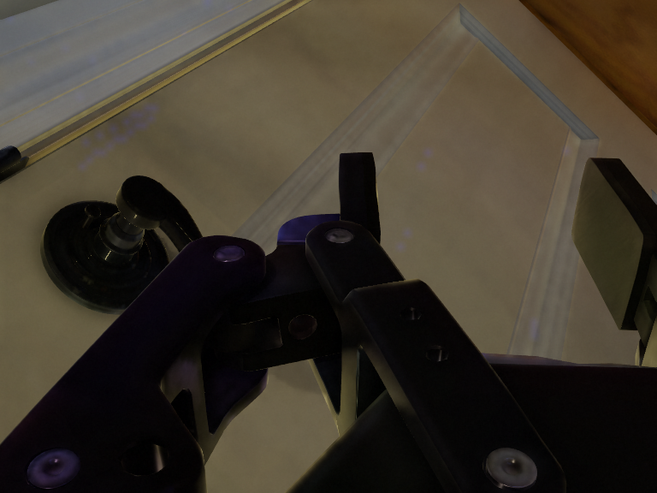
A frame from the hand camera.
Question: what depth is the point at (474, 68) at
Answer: Roughly 81.0 cm.

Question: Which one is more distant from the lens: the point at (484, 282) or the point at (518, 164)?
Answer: The more distant is the point at (518, 164).

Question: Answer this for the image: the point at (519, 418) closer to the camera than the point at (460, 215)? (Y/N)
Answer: Y.

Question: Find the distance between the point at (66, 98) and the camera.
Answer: Close to 40.0 cm.

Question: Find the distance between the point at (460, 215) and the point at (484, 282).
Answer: They're about 6.8 cm apart.

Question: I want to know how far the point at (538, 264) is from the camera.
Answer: Around 64.3 cm.

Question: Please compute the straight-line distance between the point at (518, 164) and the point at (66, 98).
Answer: About 47.7 cm, straight-line.

